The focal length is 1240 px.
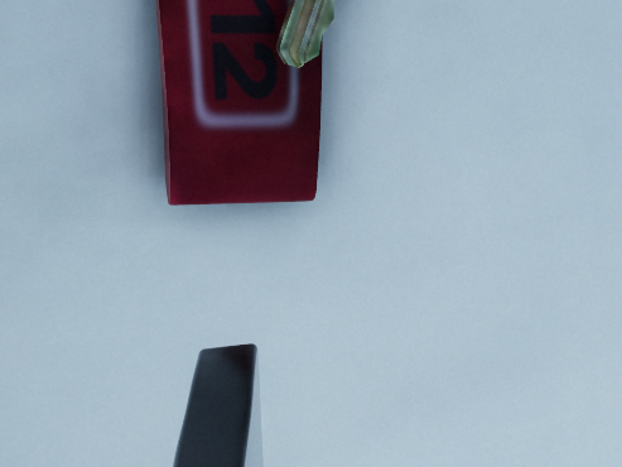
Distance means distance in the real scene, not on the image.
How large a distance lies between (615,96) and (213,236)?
85 mm

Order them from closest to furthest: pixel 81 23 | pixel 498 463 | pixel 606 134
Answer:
pixel 81 23 → pixel 606 134 → pixel 498 463

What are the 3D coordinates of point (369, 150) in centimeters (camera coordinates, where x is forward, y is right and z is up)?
(24.1, 1.1, 1.6)

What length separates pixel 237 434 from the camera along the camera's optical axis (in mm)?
128

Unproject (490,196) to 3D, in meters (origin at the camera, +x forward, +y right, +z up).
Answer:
(0.249, 0.036, 0.008)

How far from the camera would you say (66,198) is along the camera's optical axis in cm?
23.4

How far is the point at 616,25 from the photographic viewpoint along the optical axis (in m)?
0.240

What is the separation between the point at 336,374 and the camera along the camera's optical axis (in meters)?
0.258

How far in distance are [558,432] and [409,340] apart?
0.043m

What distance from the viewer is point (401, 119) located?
24.0 cm

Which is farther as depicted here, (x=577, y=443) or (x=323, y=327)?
(x=577, y=443)

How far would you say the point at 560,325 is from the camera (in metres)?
0.263

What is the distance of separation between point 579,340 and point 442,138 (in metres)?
0.058

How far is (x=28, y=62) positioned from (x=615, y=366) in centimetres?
14.0

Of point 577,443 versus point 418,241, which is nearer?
point 418,241

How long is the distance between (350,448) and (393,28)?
91mm

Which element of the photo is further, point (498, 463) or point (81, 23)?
point (498, 463)

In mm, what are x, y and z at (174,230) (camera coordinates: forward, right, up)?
(240, -26, 1)

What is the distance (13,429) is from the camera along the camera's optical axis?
0.820 ft

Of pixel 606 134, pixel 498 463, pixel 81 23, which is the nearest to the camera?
pixel 81 23

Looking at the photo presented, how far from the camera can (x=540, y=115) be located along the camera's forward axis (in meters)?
0.245

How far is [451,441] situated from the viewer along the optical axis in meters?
0.270

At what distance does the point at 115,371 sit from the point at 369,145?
6.8cm
